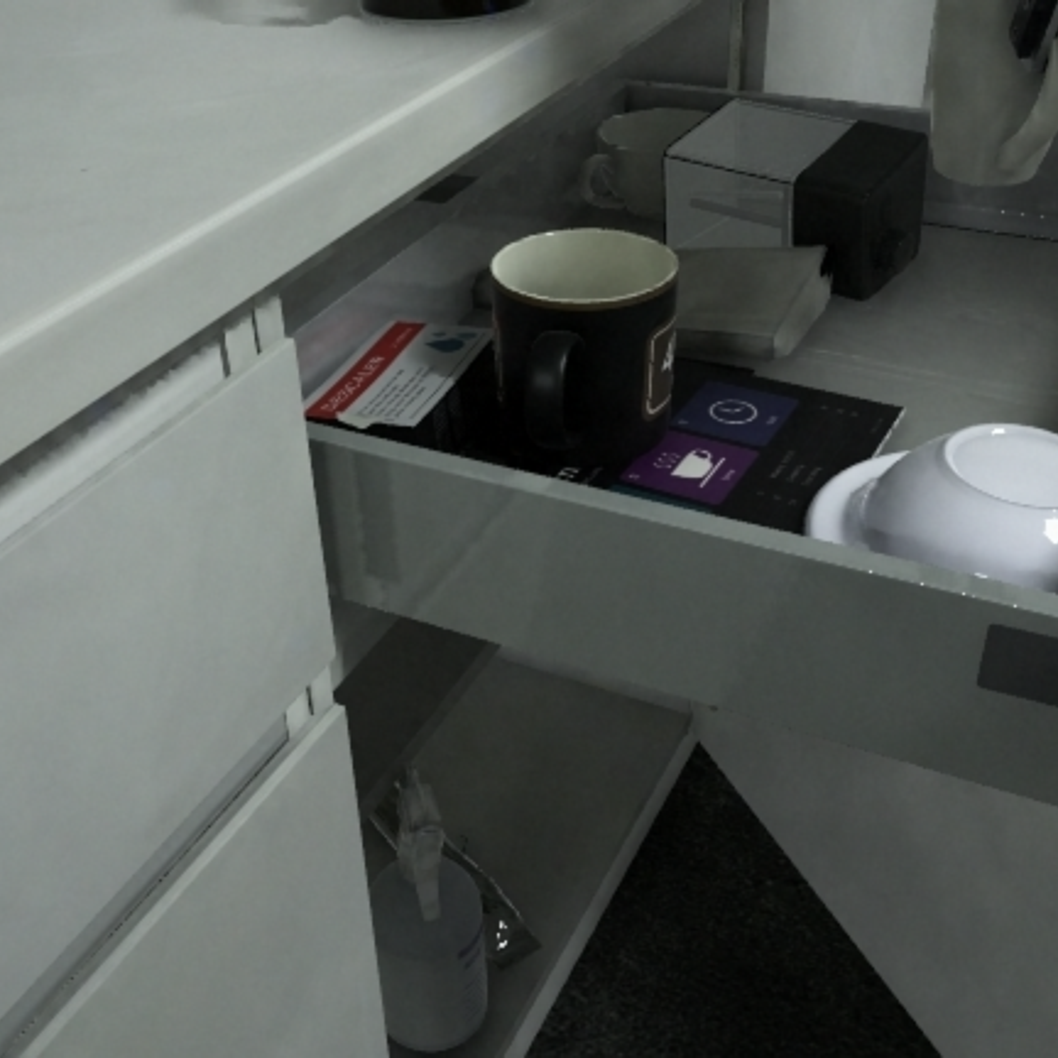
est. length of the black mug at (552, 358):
12.6 cm.
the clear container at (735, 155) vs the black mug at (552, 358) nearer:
The black mug.
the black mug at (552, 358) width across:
8.6 cm.
